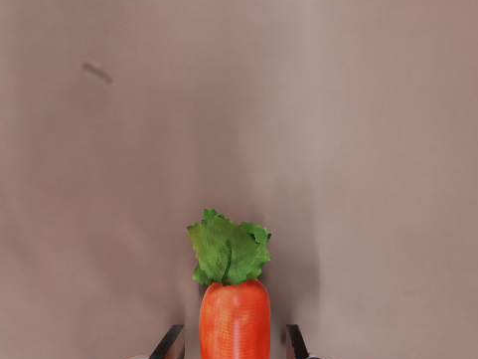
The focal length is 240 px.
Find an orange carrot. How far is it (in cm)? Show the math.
Pixel: (225, 334)
Endpoints: (199, 318), (270, 315)
Span in the image = √((270 − 199)² + (318 − 315)²) = 71 px
Physical span ≈ 3.7 cm
Depth = focal length × physical span ÷ span in the image = 240 × 3.7 ÷ 71 = 12.5 cm
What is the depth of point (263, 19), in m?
0.151
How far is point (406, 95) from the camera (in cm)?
15.4
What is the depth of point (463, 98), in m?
0.155
